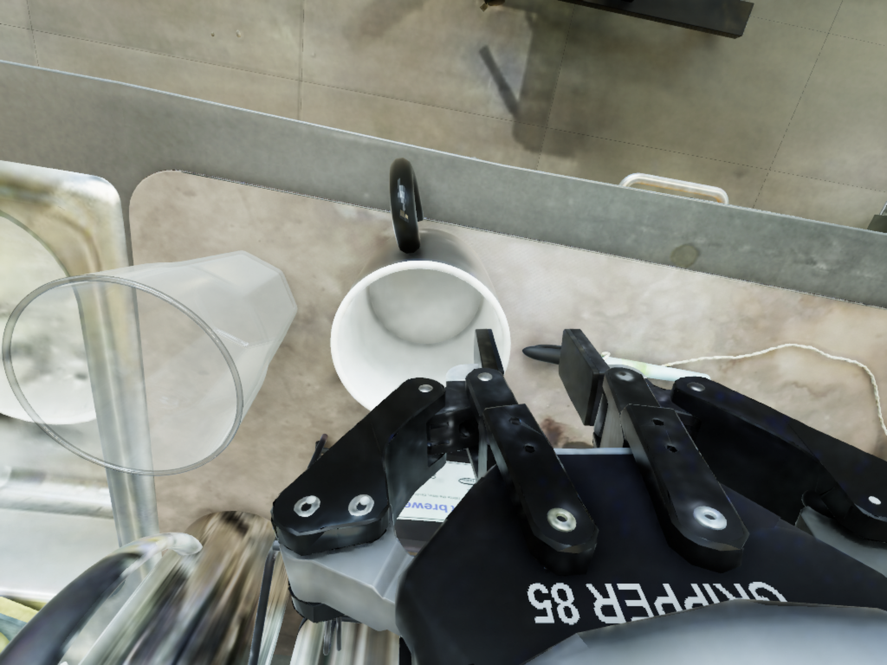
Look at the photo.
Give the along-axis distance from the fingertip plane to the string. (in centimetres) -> 11.4 cm
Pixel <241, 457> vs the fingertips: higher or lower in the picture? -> lower
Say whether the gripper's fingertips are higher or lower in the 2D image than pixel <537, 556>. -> higher
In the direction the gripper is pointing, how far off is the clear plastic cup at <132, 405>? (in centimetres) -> 2.4 cm
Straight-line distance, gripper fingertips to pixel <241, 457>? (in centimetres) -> 26.6 cm
